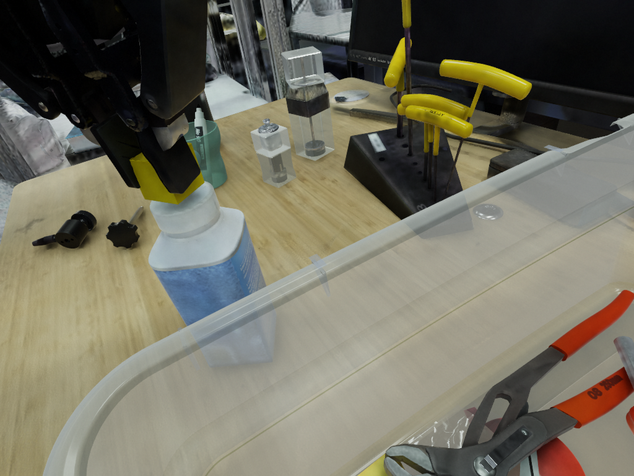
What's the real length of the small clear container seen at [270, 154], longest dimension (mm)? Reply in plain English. Best guess, 92 millimetres.
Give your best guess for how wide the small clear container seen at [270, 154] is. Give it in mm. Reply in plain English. I'd put it at 47 millimetres.
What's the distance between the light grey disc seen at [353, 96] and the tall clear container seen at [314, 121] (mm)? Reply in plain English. Close to 287 millimetres.
